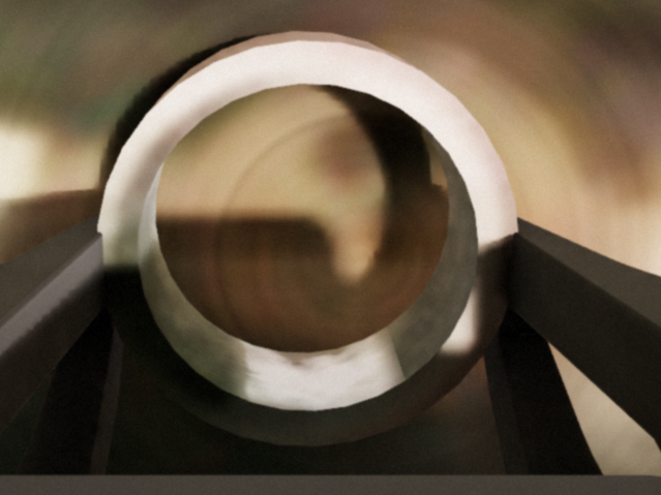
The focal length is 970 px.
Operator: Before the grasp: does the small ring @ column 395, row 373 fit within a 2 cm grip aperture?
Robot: no
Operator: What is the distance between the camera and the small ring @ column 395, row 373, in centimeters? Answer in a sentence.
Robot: It's roughly 12.6 cm from the lens.
